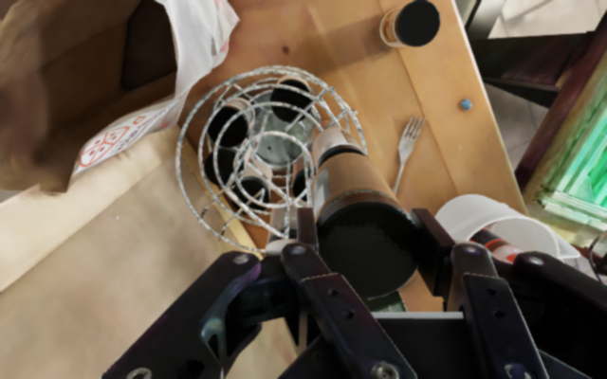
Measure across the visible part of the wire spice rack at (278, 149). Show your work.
Actual span ≈ 18.2 cm
Edges: (197, 219), (324, 82)
Apparent span = √((324 - 197)² + (219 - 82)²) = 187 px
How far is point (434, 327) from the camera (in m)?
0.093
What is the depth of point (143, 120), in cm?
27.8
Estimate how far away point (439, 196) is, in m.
0.550
